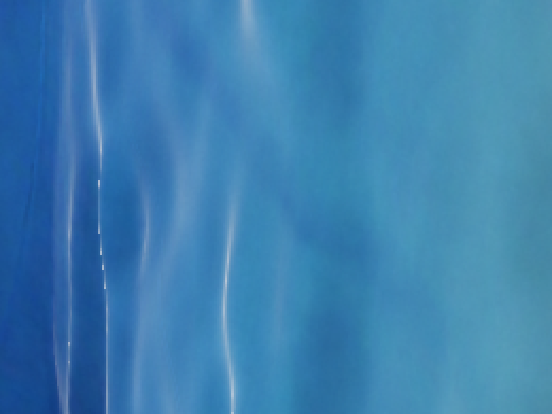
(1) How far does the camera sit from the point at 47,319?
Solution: ~423 mm
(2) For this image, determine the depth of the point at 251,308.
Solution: ~290 mm
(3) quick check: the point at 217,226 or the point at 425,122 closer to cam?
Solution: the point at 425,122
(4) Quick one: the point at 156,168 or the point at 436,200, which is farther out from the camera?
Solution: the point at 156,168
